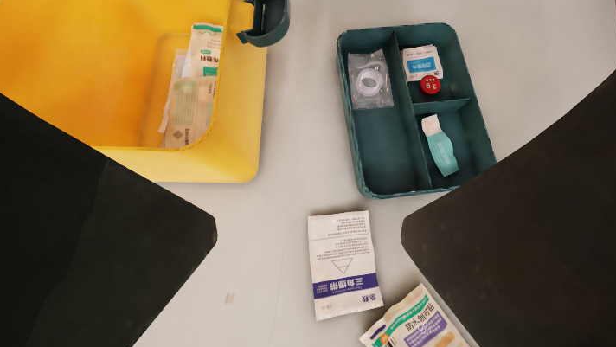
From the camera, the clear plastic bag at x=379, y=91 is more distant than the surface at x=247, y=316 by 4.1 cm.
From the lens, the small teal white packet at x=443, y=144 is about 24.5 cm away.
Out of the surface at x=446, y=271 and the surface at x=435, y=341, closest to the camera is the surface at x=446, y=271.
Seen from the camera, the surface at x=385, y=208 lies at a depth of 24.0 cm.
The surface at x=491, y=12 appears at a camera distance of 30.3 cm.
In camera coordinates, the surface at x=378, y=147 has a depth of 25.5 cm.
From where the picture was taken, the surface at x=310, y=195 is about 24.5 cm away.
